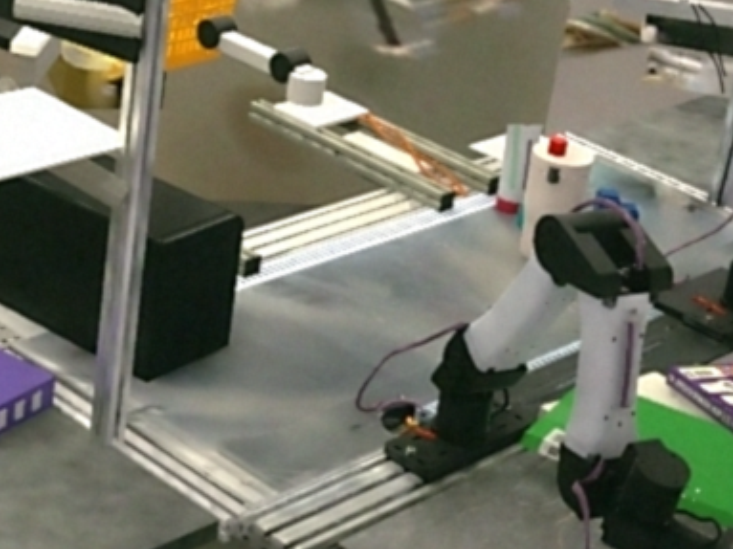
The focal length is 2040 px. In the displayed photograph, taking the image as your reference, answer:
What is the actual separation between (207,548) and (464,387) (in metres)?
1.293

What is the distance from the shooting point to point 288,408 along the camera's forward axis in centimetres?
244.4

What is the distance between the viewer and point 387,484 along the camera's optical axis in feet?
7.642

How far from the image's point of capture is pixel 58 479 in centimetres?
223.9

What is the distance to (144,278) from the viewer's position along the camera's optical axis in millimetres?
2399

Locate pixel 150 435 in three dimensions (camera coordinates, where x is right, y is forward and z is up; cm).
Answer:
(-24.8, 234.0, -18.4)

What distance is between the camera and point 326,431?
2410 mm

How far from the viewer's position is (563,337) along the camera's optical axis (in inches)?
107.14

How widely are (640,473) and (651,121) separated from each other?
5.403 ft

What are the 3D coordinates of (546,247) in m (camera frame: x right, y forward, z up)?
(0.186, 2.141, 0.028)

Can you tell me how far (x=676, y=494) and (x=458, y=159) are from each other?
3.855 feet

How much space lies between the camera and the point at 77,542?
2.137 metres

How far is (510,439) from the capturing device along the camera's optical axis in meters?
2.441

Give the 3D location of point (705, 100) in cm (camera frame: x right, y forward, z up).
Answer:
(61.5, 376.8, 31.8)

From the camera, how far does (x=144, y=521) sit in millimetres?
2192
